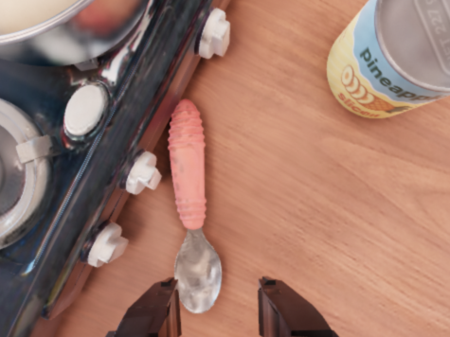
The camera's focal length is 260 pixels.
(1) What side-to-side motion aligns the claw with point 295,282? A rough figure will do.
Solution: Right 5 centimetres.
(2) Compared with the jaws, is the spoon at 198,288 on the left or the right?
Solution: Left.
(3) Compute the displacement from the fingertips to point 214,150 in the end-effector frame. A rough figure will do.
Solution: Left 0 centimetres, up 8 centimetres, forward 5 centimetres.
(4) Camera view: point 332,287 left or right of the gripper?
Solution: Right.
(5) What forward advance puts the fingertips level with the spoon? A rough figure will do.
Solution: Around 4 centimetres.
(6) Report the depth value at point 295,282. A rough figure will do.
Solution: Around 18 centimetres.
